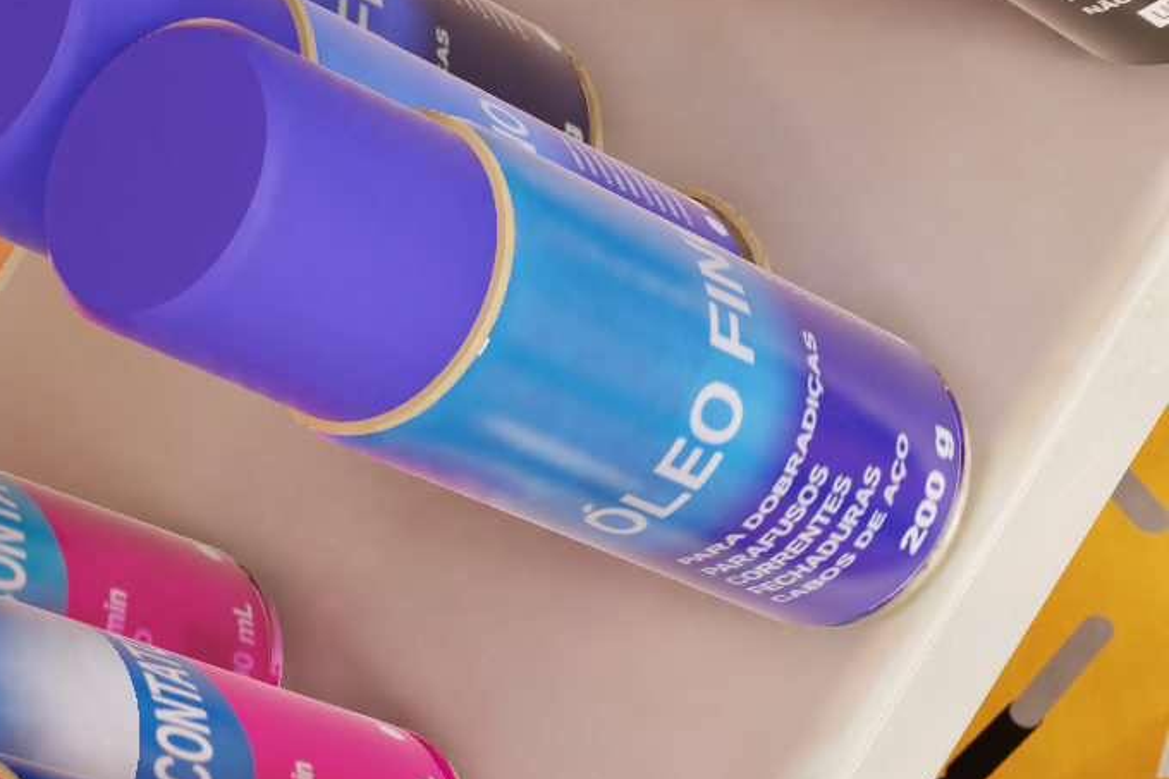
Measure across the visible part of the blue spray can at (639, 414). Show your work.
Actual size ≈ 5.5 cm
Edge pixels: (582, 541), (718, 245)
Size in the image = √((718 − 582)² + (541 − 245)²) = 326 px
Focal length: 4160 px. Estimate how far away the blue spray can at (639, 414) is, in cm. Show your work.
Distance = focal length × actual size ÷ size in the image = 4160 × 5.5 ÷ 326 = 70.2 cm
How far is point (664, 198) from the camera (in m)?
0.784
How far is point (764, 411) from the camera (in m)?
0.705
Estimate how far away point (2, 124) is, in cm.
65.9
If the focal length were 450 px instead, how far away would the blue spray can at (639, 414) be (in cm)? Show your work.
Distance = focal length × actual size ÷ size in the image = 450 × 5.5 ÷ 326 = 7.6 cm
